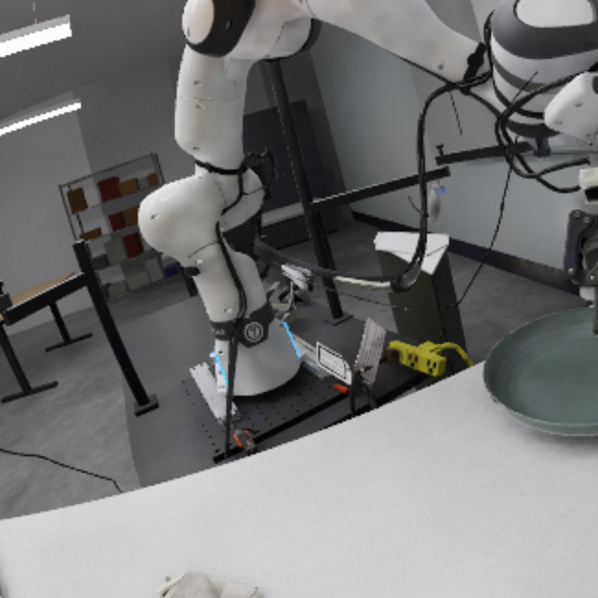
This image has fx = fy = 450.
Question: Give an estimate of the distance between the point at (468, 433) and the point at (501, 464).
a) 13 cm b) 24 cm c) 7 cm d) 45 cm
Answer: c

Question: Depth estimate for the point at (438, 413), please.
a) 34 cm b) 51 cm
Answer: b

Question: Is the gap between the camera and the point at (468, 433) smaller than 25 cm?
a) Yes b) No
Answer: b

